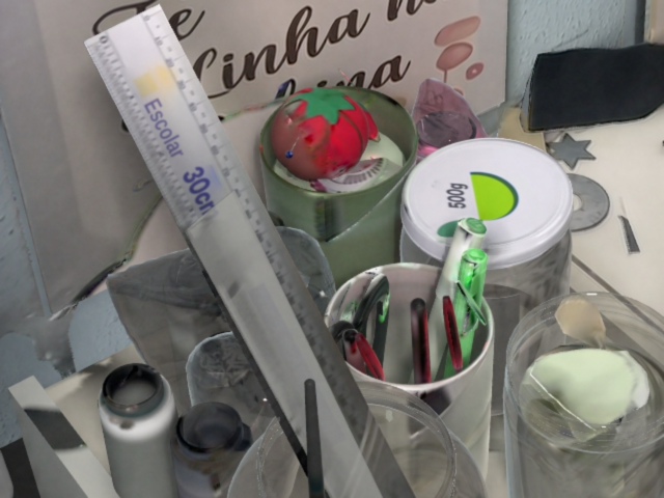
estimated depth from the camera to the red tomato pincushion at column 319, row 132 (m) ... 0.78
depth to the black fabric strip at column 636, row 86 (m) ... 0.98
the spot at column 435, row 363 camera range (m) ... 0.77
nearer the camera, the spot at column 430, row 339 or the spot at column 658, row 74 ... spot at column 430, row 339
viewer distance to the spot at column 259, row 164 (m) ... 0.87
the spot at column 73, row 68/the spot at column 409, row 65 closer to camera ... spot at column 73, row 68
